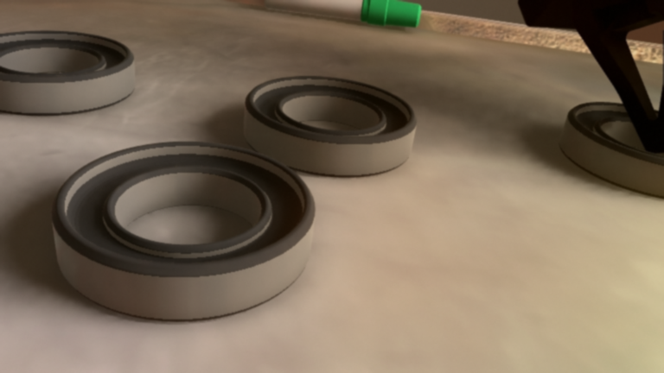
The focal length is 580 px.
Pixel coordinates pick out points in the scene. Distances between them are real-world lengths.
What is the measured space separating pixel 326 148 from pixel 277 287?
0.247 feet

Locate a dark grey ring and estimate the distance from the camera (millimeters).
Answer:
[110, 73], 252 millimeters

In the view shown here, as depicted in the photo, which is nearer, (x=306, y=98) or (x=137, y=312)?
(x=137, y=312)

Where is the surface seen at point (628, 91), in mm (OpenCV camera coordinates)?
(140, -45, 272)

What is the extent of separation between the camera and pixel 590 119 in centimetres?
28.7

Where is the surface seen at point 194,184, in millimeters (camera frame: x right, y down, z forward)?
(-46, -1, 191)

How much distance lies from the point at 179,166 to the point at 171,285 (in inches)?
2.33

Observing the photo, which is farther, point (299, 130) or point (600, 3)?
point (600, 3)

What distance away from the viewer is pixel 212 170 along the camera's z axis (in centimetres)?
18.9

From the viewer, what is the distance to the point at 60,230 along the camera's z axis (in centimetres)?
14.7

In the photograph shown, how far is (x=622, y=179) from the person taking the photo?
9.58 inches

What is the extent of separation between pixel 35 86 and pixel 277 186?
119 millimetres

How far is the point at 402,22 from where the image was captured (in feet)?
1.482

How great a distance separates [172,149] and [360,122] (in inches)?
3.93

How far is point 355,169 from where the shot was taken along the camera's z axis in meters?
0.223

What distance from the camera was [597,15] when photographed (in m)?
0.273

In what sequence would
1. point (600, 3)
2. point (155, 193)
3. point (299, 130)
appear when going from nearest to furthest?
1. point (155, 193)
2. point (299, 130)
3. point (600, 3)

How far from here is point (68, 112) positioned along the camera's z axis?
0.804 feet
